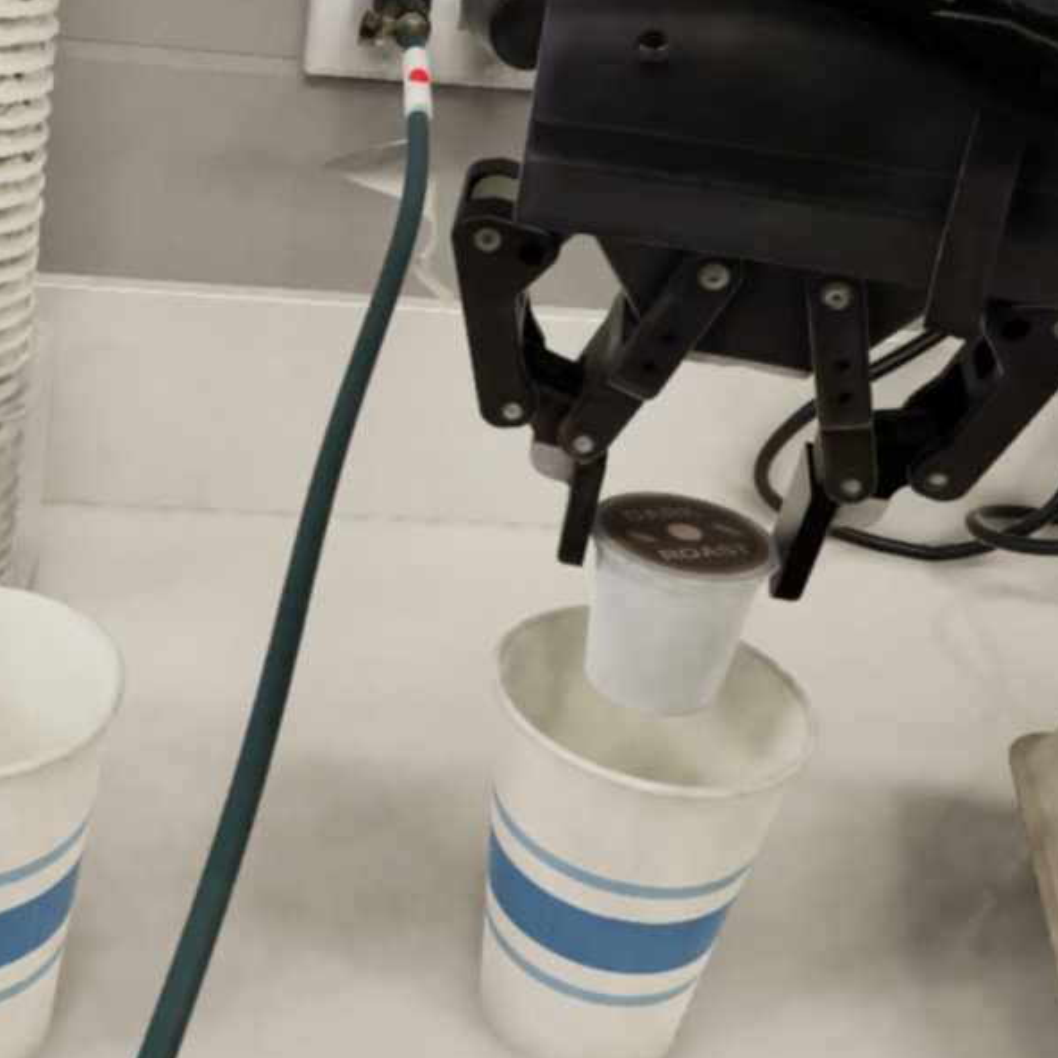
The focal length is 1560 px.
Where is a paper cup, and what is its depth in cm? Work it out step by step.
Position in the image: (606, 844)
Endpoints: (489, 839), (759, 847)
Span in pixels = √((759 − 489)² + (847 − 839)²) = 270 px
Physical span ≈ 7.3 cm
Distance from the camera = focal length × physical span ÷ span in pixels = 1560 × 7.3 ÷ 270 = 42.2 cm
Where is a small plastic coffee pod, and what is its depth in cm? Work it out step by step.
Position in the image: (680, 554)
Endpoints: (651, 714), (694, 498)
Span in pixels = √((694 − 651)² + (714 − 498)²) = 220 px
Physical span ≈ 6.0 cm
Distance from the camera = focal length × physical span ÷ span in pixels = 1560 × 6.0 ÷ 220 = 42.5 cm
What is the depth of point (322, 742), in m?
0.582
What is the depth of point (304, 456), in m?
0.736
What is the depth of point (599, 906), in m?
0.410
